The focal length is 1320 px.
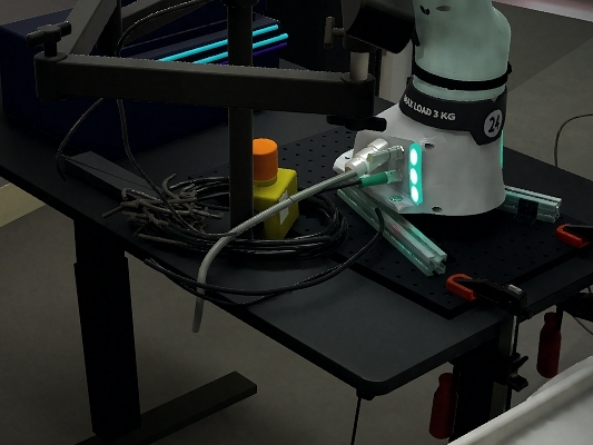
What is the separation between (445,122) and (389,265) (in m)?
0.178

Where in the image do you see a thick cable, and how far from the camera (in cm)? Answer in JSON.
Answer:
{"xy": [218, 244], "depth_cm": 151.5}

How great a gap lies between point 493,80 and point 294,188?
0.274 metres

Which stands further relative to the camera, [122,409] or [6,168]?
[122,409]

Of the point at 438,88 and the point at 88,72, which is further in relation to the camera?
the point at 438,88

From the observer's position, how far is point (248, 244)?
1545mm

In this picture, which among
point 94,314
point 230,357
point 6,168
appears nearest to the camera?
point 6,168

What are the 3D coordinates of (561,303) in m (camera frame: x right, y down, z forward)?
(0.334, 0.102, 1.668)

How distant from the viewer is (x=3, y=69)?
1.916 metres

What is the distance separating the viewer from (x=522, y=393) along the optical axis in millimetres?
2760

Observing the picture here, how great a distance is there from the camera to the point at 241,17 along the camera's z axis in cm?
143.9

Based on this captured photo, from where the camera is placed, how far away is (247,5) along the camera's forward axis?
4.683 feet

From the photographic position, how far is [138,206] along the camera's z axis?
5.471 ft

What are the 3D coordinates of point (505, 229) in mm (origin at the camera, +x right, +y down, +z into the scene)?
(261, 9, 1646)

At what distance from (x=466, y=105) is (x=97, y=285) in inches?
37.83

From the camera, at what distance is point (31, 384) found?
2720 millimetres

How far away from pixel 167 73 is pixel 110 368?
1.470 m

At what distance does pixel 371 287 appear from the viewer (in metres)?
1.526
